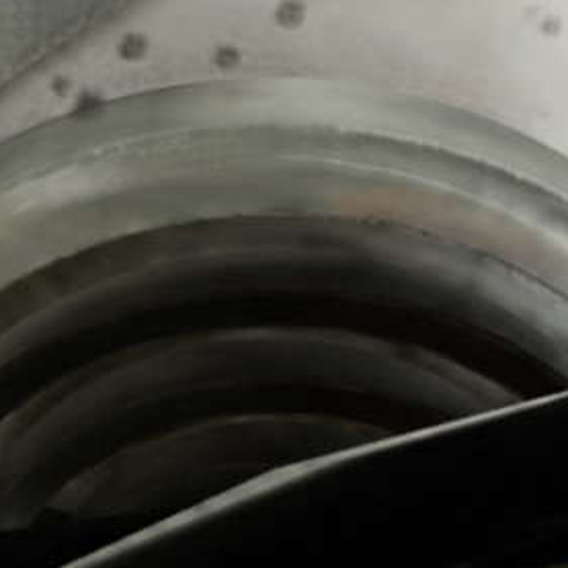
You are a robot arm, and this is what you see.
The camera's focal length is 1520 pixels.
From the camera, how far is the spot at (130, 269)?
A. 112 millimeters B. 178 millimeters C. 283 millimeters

B

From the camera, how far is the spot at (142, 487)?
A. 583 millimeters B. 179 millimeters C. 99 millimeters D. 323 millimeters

B

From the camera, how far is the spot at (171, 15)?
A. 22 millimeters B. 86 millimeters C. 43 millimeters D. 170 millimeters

D

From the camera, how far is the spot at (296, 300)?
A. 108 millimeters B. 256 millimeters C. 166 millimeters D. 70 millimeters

C

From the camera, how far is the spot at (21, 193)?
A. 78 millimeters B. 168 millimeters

B

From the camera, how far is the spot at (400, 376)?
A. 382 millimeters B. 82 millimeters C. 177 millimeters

C

